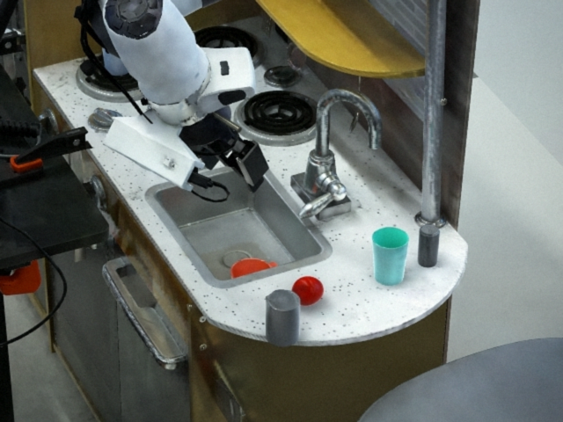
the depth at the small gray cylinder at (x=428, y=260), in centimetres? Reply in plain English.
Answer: Looks like 278cm.
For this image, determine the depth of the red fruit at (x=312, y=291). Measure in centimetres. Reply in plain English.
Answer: About 269cm from the camera.
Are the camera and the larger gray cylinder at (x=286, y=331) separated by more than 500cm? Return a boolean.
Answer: false
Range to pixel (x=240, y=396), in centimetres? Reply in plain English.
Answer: 286cm or so.
